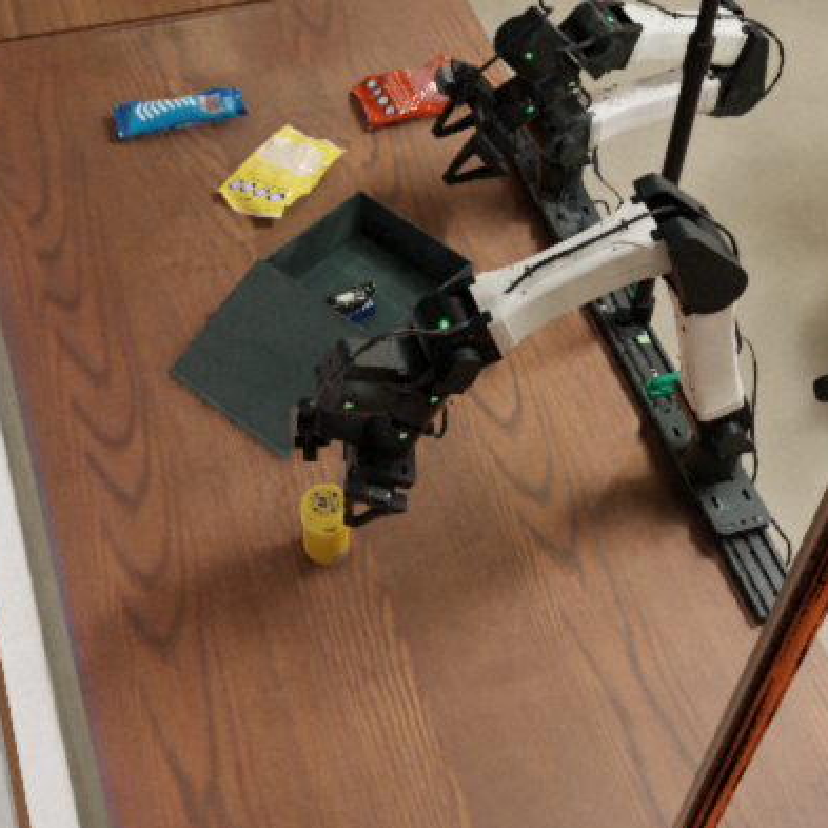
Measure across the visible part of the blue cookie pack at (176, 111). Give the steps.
Physical span ≈ 17.9 cm
Edges: (116, 121), (242, 102)
Apparent span = √((242 − 116)² + (121 − 102)²) = 127 px
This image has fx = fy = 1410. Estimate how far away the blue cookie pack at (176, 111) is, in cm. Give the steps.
Distance = focal length × physical span / apparent span = 1410 × 17.9 / 127 = 198.7 cm
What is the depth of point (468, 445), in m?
1.715
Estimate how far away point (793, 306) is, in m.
2.908
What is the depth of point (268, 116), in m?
2.048
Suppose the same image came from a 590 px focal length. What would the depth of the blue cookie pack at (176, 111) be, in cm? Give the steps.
Distance = focal length × physical span / apparent span = 590 × 17.9 / 127 = 83.2 cm
